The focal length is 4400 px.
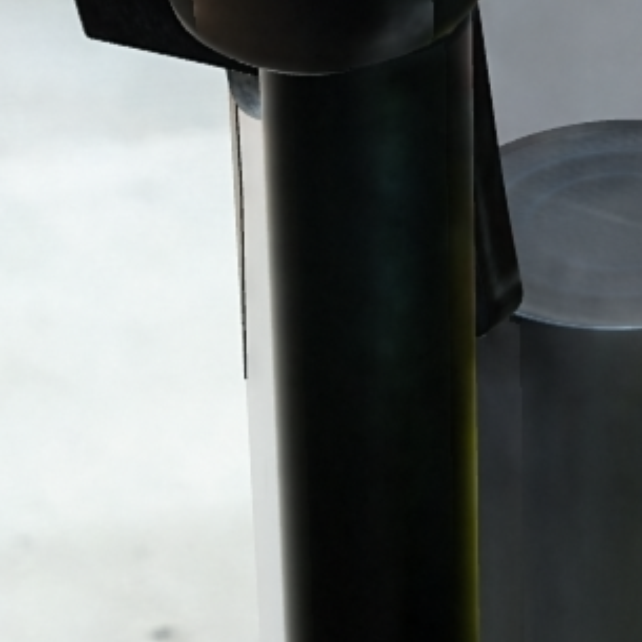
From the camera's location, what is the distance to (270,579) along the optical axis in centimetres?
119.3

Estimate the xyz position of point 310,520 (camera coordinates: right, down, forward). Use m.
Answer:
(-0.001, 0.015, 0.340)

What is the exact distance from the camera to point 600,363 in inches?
18.72

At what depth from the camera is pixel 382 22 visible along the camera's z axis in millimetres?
312

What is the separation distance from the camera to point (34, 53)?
6.774 feet

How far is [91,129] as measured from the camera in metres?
2.006

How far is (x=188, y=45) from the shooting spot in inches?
16.58

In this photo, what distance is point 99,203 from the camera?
6.410 ft

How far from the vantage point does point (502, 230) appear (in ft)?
1.483

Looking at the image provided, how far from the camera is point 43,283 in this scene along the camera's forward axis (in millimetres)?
1902
